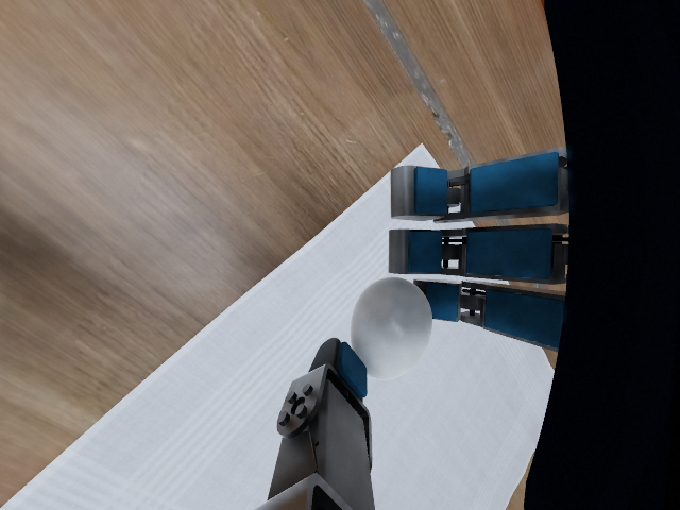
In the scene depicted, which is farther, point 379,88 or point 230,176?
point 379,88

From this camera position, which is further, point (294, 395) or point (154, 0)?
point (154, 0)

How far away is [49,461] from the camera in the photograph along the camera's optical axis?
0.11 meters

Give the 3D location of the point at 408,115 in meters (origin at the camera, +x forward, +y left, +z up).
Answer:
(0.193, -0.065, 0.132)

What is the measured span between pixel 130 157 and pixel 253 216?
0.07m

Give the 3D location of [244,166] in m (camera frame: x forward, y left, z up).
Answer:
(0.141, 0.066, 0.061)

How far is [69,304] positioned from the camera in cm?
11.0

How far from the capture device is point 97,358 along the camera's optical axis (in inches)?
4.48

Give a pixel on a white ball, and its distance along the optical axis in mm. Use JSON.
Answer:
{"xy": [379, 328], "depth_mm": 104}

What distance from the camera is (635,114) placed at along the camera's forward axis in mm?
18

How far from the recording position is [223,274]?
13.7 centimetres

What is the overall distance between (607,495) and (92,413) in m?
0.20

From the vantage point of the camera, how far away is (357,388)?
9.3 centimetres

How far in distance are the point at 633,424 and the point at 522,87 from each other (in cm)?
38.8

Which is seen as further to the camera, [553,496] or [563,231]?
[563,231]

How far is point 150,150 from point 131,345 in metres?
0.12

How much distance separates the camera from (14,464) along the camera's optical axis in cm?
10.3

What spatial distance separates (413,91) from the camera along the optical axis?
0.20 m
